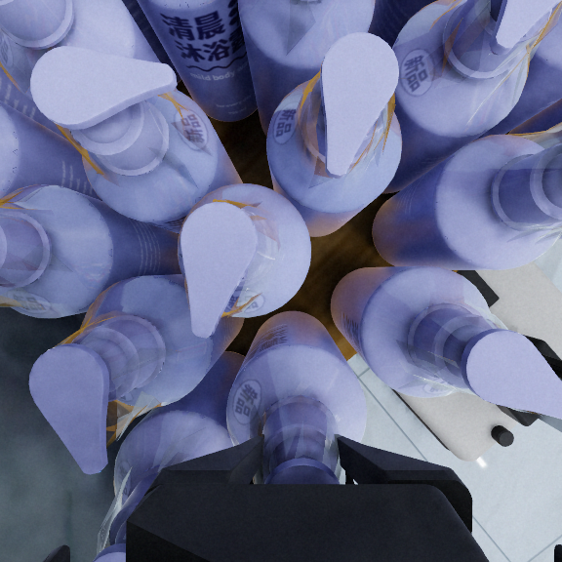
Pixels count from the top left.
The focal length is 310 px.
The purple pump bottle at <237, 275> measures 0.078 meters across.
